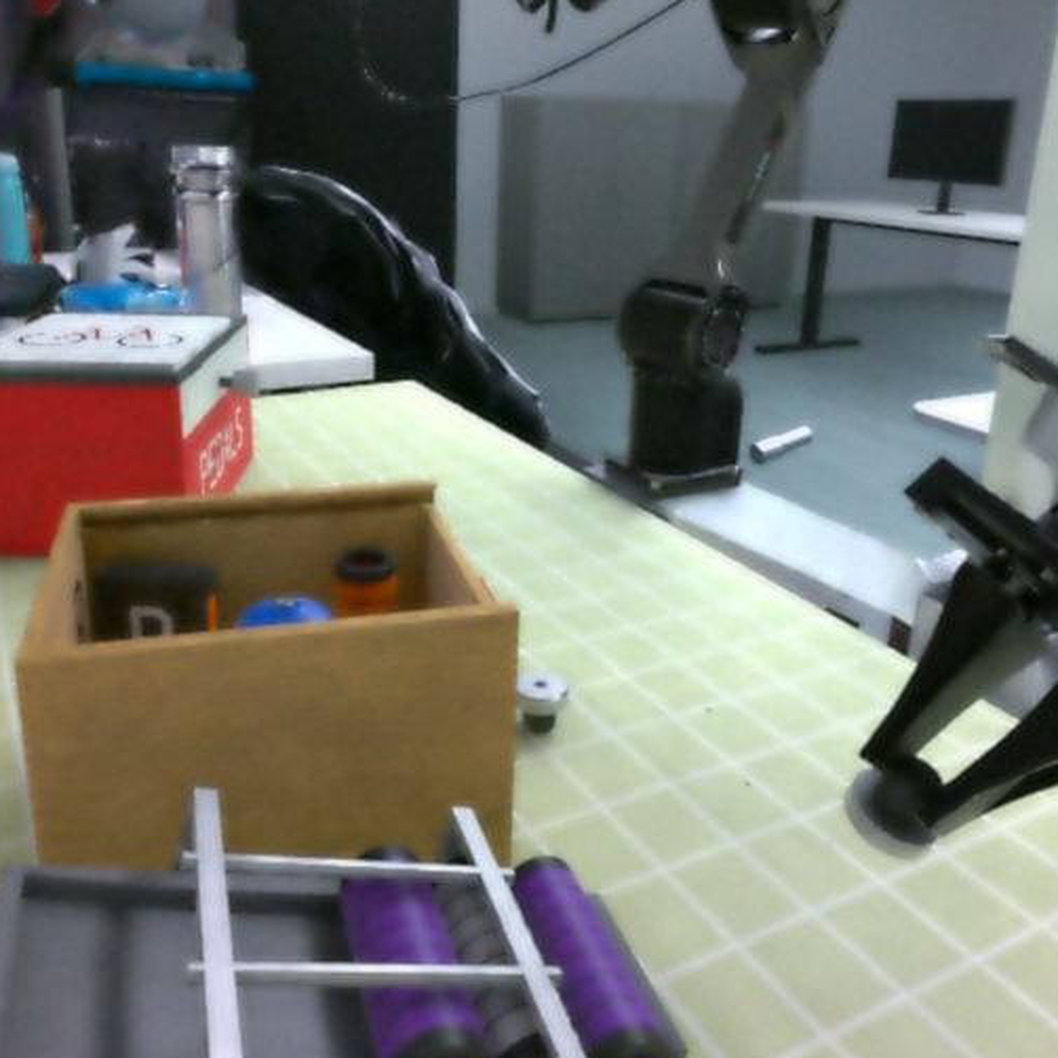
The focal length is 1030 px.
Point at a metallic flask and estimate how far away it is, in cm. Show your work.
Pixel: (203, 222)
Edges: (177, 230), (238, 229)
Size in the image = sqrt((238 - 177)**2 + (230 - 229)**2) = 61 px
True size ~ 7.9 cm
Distance from the camera = focal length * true size / size in the image = 1030 * 7.9 / 61 = 133.4 cm
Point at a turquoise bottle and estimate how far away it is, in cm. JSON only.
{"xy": [3, 226], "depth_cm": 158.7}
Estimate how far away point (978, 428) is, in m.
0.89
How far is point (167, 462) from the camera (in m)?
0.71
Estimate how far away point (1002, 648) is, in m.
0.33
